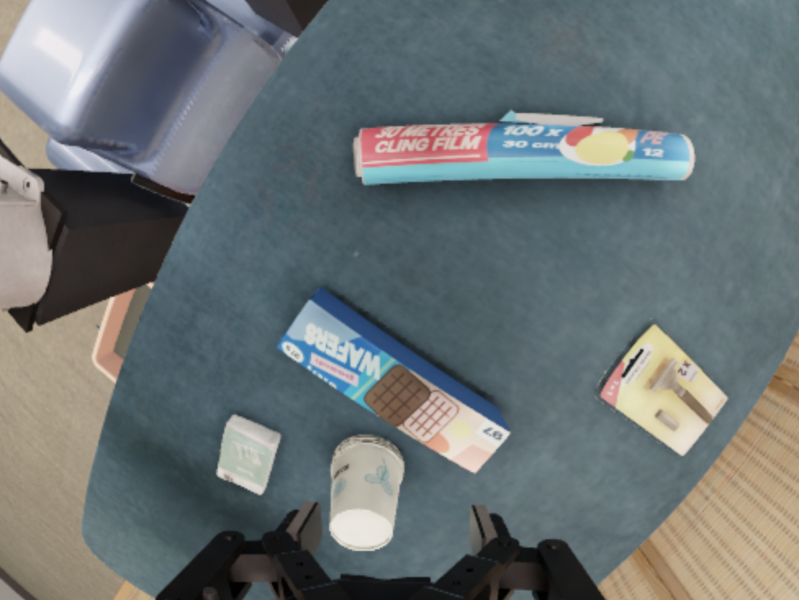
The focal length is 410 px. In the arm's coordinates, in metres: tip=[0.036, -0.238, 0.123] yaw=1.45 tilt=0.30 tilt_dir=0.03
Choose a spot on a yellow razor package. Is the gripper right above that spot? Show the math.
Yellow razor package: at (691, 404)
Where the gripper would land: (395, 392)
Error right in the image ≈ 0.330 m
Error up in the image ≈ -0.060 m
Image right, in the arm's axes = (cos(yaw), sin(yaw)) = (cos(1.45), sin(1.45)) = (0.121, 0.993)
Image up, in the arm's axes = (-sin(yaw), cos(yaw)) = (-0.993, 0.121)
Move = error right × image right + error up × image up = 0.330 × (0.121, 0.993) + (-0.060) × (-0.993, 0.121) = (0.100, 0.320) m
Goal = tip + move = (0.036, -0.238) + (0.100, 0.320) = (0.136, 0.082) m
Distance to move = √(0.100² + 0.320²) = 0.335 m
Lined up (within 0.02 m)? 0.335 ≥ 0.02, so no
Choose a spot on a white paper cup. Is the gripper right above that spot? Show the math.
White paper cup: at (357, 471)
Where the gripper would land: (395, 392)
Error right in the image ≈ -0.034 m
Error up in the image ≈ -0.077 m
Image right, in the arm's axes = (cos(yaw), sin(yaw)) = (cos(1.45), sin(1.45)) = (0.121, 0.993)
Image up, in the arm's axes = (-sin(yaw), cos(yaw)) = (-0.993, 0.121)
Move = error right × image right + error up × image up = -0.034 × (0.121, 0.993) + (-0.077) × (-0.993, 0.121) = (0.072, -0.043) m
Goal = tip + move = (0.036, -0.238) + (0.072, -0.043) = (0.108, -0.281) m
Distance to move = √(0.072² + (-0.043)²) = 0.084 m
Lined up (within 0.02 m)? 0.084 ≥ 0.02, so no
